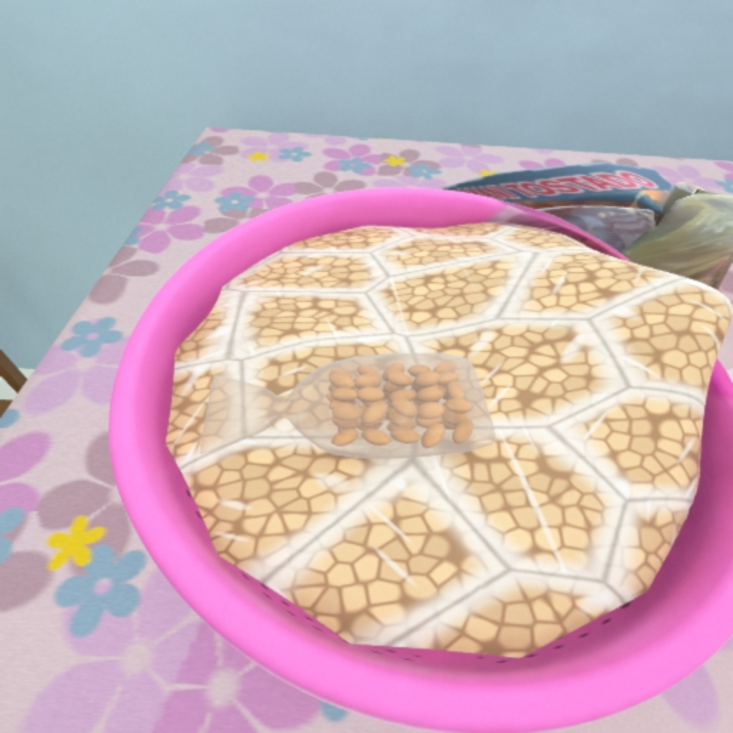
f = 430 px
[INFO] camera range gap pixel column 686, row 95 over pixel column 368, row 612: 59.8 cm.
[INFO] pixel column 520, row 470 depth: 20.1 cm.
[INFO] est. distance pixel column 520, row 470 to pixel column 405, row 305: 12.2 cm.
